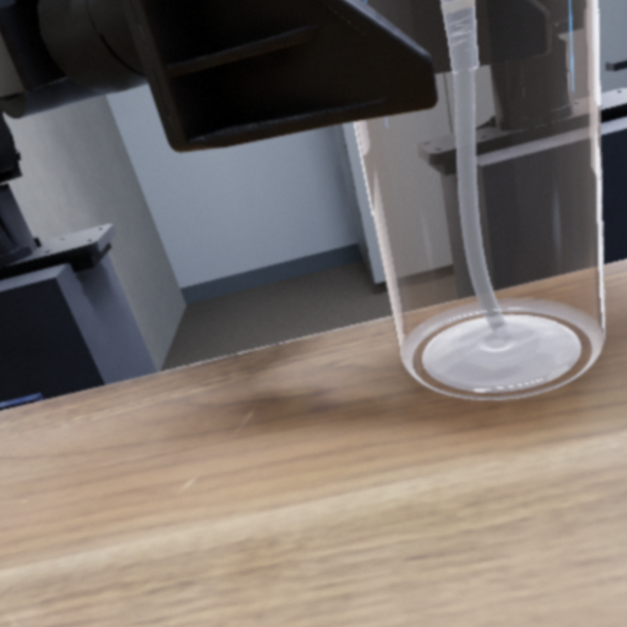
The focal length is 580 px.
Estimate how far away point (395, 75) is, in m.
0.146
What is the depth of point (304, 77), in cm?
16.3
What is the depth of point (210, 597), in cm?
14.6
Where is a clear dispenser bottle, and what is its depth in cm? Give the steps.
Pixel: (509, 304)
Opposite edges: (368, 196), (602, 191)
Size in the image = sqrt((602 - 368)^2 + (196 - 191)^2) = 234 px
Actual size ≈ 6.6 cm
Distance = focal length * actual size / size in the image = 580 * 6.6 / 234 = 16.4 cm
